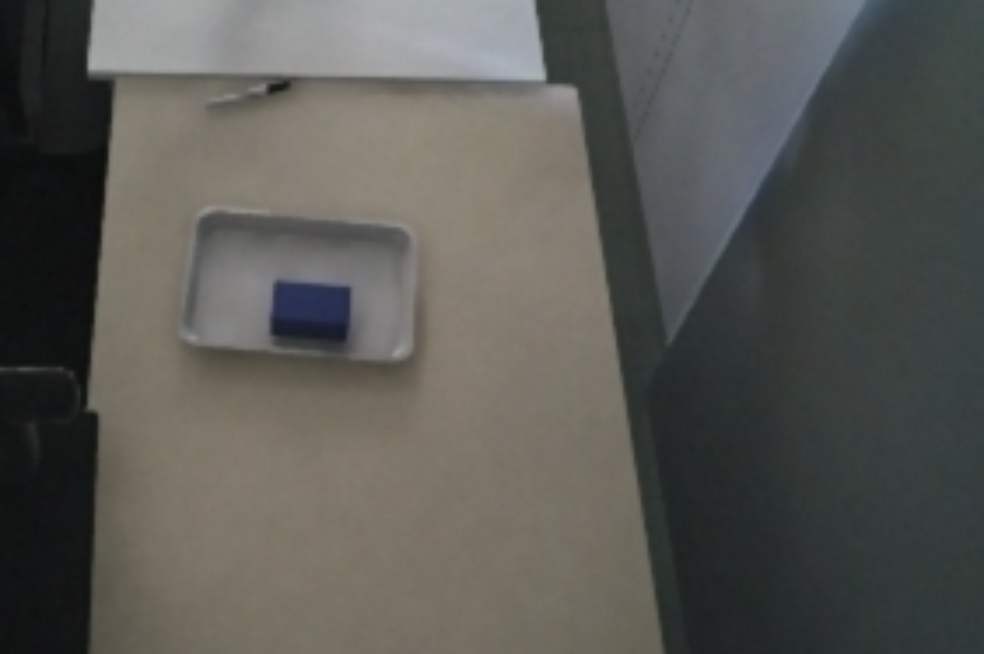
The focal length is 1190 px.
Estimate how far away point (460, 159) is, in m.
1.873
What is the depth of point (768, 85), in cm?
209.1
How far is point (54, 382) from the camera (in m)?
1.390
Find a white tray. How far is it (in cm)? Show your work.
Location: (236, 292)
Endpoints: (186, 274), (412, 294)
Apparent size = sqrt((412 - 186)^2 + (294 - 274)^2) = 227 px
True size ≈ 32.9 cm
Distance from the camera = focal length * true size / apparent size = 1190 * 32.9 / 227 = 172.5 cm
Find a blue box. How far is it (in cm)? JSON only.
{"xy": [309, 320], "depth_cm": 166.0}
